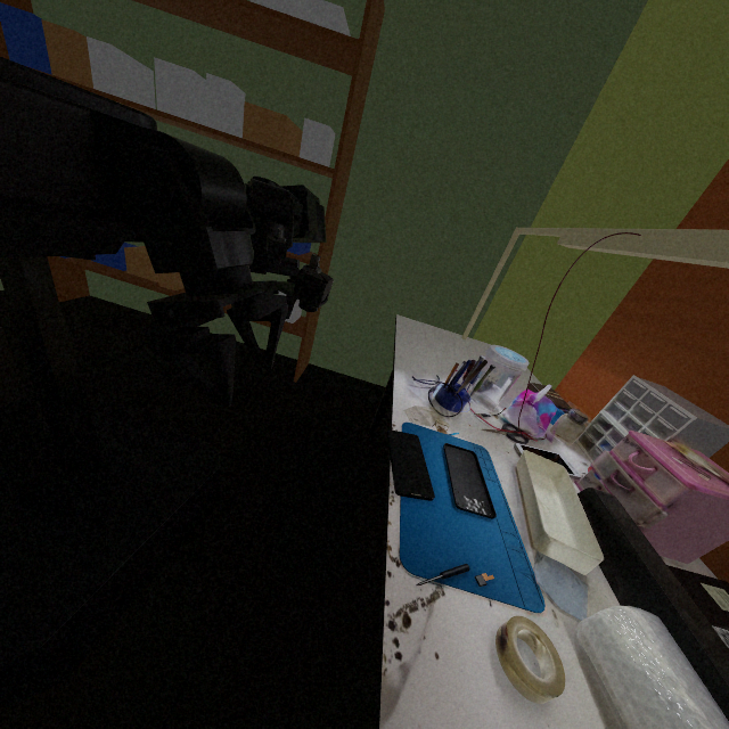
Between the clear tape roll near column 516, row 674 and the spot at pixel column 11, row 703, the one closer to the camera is the clear tape roll near column 516, row 674.
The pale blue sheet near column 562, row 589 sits 386 mm from the camera.
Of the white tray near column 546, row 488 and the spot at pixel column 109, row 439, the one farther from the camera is the spot at pixel column 109, row 439.
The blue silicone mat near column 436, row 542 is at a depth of 393 mm.
